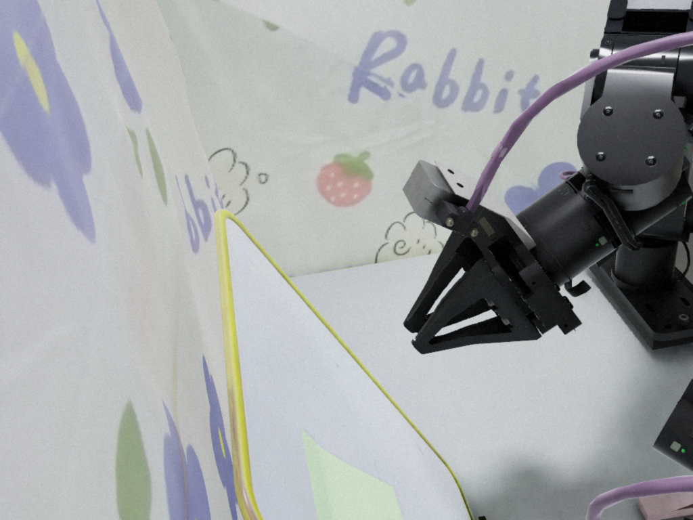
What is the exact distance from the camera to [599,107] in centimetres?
44.9

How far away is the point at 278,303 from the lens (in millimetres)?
531

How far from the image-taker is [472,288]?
0.51 m

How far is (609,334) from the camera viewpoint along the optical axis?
0.90m

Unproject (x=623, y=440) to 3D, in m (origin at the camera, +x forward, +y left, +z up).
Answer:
(0.765, -0.264, -0.172)

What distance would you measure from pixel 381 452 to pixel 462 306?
115 millimetres

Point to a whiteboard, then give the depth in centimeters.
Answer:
(271, 397), 41.6 centimeters

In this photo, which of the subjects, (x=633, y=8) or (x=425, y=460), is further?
(x=425, y=460)

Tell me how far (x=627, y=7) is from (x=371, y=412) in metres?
0.33

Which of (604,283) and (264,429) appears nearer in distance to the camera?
(264,429)

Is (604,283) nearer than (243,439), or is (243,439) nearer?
(243,439)

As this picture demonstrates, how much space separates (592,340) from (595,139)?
491mm

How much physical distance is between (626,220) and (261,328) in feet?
0.79

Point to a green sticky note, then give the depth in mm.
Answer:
(342,496), 419 mm

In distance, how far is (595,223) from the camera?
0.51m

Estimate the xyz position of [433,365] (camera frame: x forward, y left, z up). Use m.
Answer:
(0.885, -0.096, -0.116)

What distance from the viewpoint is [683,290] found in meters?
0.88

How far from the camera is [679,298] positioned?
2.845 feet

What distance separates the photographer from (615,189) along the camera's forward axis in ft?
1.46
